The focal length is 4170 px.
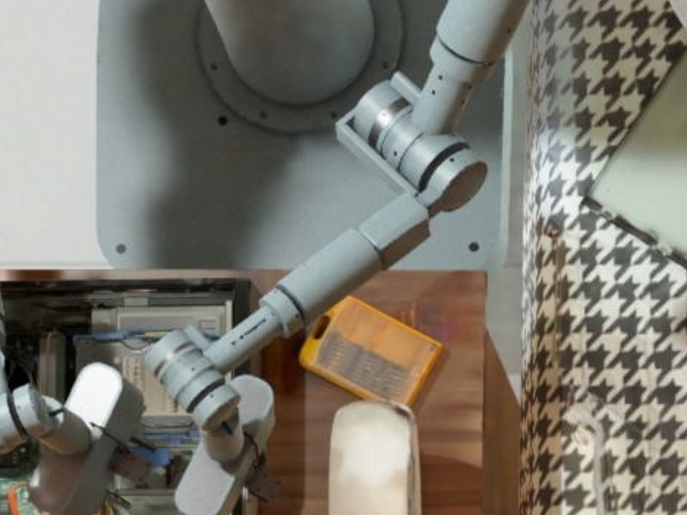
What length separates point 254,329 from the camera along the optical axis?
4.116 meters

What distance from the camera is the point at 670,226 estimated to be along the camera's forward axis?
15.365ft

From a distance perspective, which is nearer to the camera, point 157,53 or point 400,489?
point 400,489

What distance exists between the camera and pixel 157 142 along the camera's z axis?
16.804 ft

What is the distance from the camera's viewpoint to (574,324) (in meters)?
4.677

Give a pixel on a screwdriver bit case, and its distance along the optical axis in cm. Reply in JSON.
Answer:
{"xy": [403, 360], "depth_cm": 454.3}

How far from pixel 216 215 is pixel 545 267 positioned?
0.545 metres

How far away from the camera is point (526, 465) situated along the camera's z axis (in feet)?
15.637

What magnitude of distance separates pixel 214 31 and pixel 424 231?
1009 millimetres

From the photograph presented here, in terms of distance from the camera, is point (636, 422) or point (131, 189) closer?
point (636, 422)

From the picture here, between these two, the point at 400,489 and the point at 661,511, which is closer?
the point at 400,489

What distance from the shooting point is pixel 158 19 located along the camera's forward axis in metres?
5.150

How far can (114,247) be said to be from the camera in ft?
16.744

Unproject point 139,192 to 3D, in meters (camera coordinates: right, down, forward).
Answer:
(-0.249, -0.080, 5.113)

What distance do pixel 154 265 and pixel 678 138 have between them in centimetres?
73.9

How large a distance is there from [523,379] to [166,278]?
0.581m

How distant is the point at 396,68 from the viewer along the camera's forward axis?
5.108 m

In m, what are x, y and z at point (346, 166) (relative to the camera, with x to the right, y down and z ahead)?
(0.004, -0.112, 5.092)
